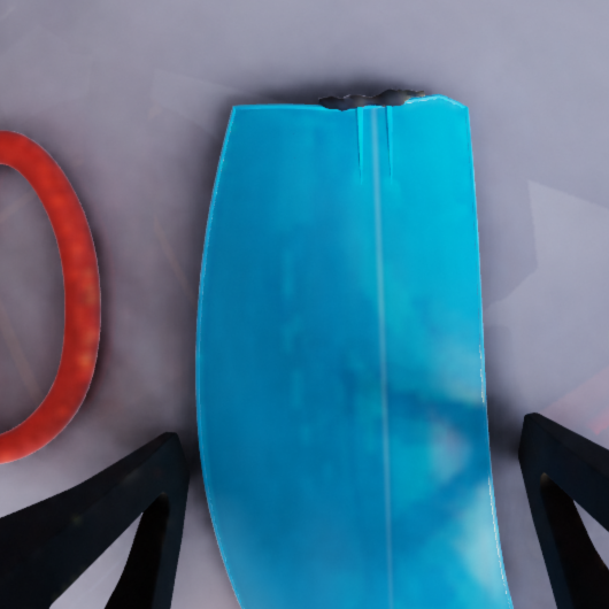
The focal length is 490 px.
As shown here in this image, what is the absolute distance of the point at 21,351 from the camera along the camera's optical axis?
0.384 feet

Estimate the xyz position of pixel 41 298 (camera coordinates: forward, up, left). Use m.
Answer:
(0.114, -0.001, 0.067)

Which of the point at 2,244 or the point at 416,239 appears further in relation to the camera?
the point at 2,244

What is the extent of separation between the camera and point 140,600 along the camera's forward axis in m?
0.087

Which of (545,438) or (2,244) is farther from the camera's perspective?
(2,244)

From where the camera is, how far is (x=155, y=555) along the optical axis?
9.3 centimetres

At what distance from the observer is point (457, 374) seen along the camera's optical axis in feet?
0.322

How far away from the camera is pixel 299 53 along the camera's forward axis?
0.099 m

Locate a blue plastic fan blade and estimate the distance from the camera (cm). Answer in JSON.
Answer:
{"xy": [363, 224], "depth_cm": 9.2}

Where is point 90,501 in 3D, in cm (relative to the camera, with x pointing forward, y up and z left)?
(7.3, -3.4, 3.6)

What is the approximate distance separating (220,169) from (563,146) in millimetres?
77

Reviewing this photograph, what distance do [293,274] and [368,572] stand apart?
7.1cm

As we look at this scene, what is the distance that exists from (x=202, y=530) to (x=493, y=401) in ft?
0.262

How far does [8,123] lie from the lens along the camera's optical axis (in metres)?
0.109

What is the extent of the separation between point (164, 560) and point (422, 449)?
60 millimetres

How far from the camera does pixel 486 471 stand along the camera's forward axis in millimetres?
104

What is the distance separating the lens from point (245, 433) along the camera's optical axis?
0.335 feet
